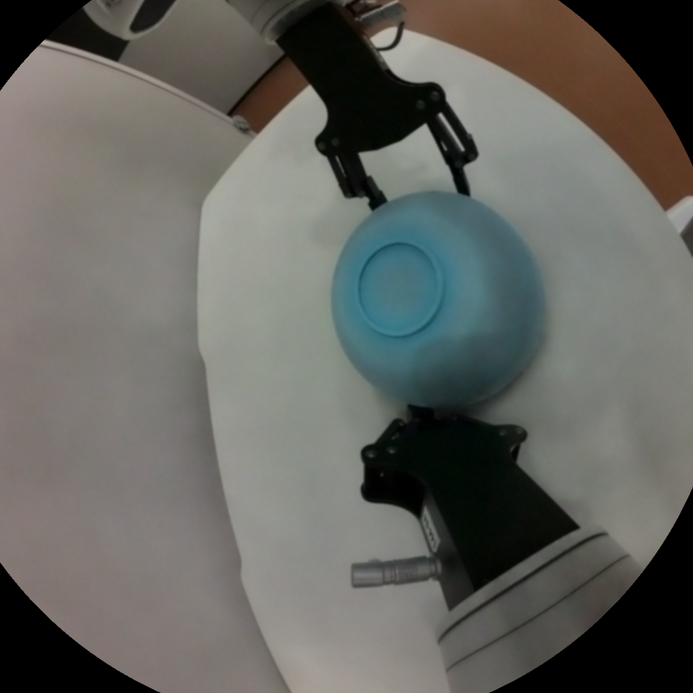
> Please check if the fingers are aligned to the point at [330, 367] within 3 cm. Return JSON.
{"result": false}
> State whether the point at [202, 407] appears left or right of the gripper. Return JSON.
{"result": "left"}
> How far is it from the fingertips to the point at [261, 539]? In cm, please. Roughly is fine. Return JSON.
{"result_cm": 27}
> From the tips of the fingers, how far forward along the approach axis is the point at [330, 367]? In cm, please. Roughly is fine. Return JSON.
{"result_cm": 7}
